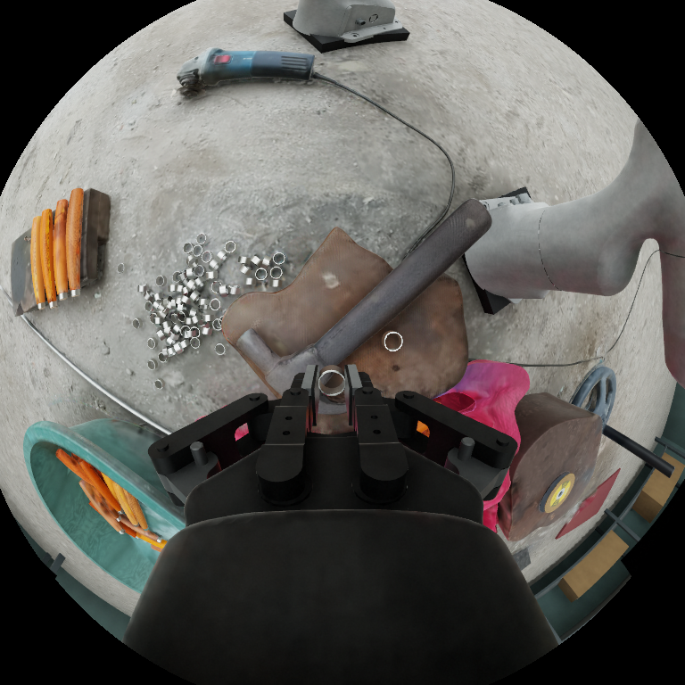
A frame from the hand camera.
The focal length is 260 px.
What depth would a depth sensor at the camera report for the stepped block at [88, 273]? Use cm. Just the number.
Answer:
25.0
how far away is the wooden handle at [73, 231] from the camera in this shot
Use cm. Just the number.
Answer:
20.6
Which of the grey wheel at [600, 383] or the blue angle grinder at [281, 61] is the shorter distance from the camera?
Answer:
blue angle grinder
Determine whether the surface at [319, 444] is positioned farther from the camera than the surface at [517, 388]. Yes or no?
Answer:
no
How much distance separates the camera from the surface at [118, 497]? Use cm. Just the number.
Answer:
35.6
